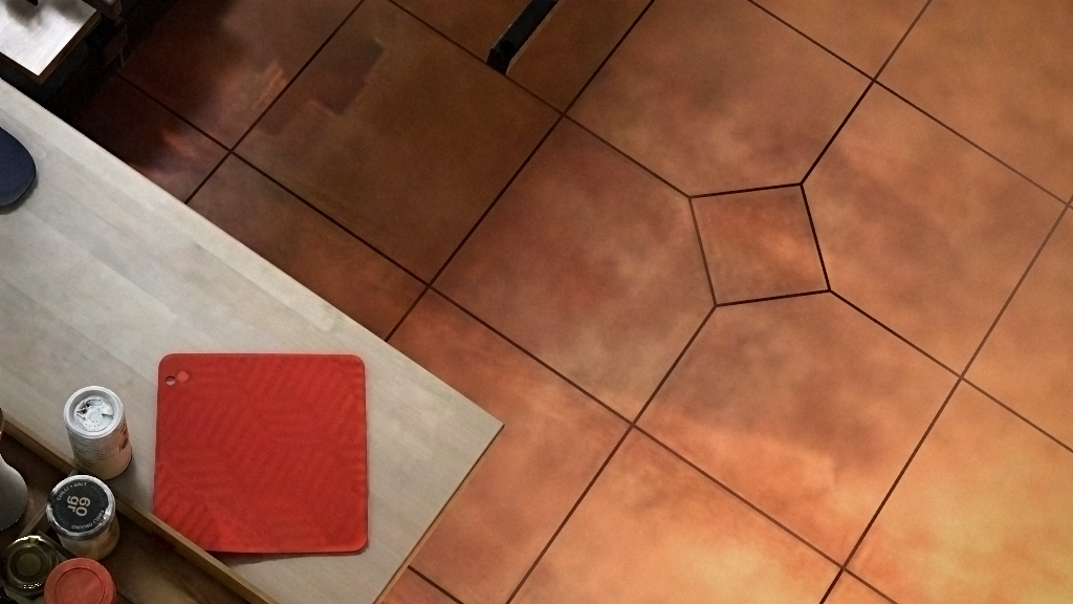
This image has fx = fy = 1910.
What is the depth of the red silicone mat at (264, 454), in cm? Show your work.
Physical size ~ 18.8 cm
Opposite edges: (155, 454), (366, 454)
Size in the image = 366 - 155 = 211 px
Depth = focal length * physical size / size in the image = 1910 * 18.8 / 211 = 170.2 cm
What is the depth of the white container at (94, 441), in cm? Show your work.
Physical size ~ 4.9 cm
Opposite edges: (69, 439), (126, 427)
Size in the image = sqrt((126 - 69)**2 + (439 - 427)**2) = 58 px
Depth = focal length * physical size / size in the image = 1910 * 4.9 / 58 = 161.4 cm
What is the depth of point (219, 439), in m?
1.71
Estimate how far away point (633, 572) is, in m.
2.68
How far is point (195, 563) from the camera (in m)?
1.66
